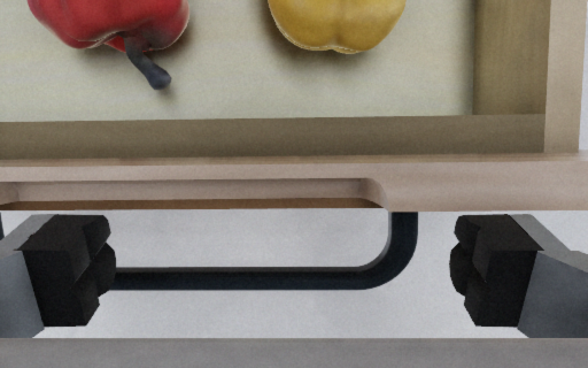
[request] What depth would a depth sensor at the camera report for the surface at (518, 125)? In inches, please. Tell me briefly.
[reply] Looks like 6.2 inches.
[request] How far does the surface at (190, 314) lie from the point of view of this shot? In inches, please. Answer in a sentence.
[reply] It's roughly 12.2 inches from the lens.
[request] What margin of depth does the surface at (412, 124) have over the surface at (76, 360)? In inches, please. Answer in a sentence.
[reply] It's 4.5 inches deeper.
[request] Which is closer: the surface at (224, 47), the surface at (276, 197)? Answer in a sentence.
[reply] The surface at (276, 197) sits closer.
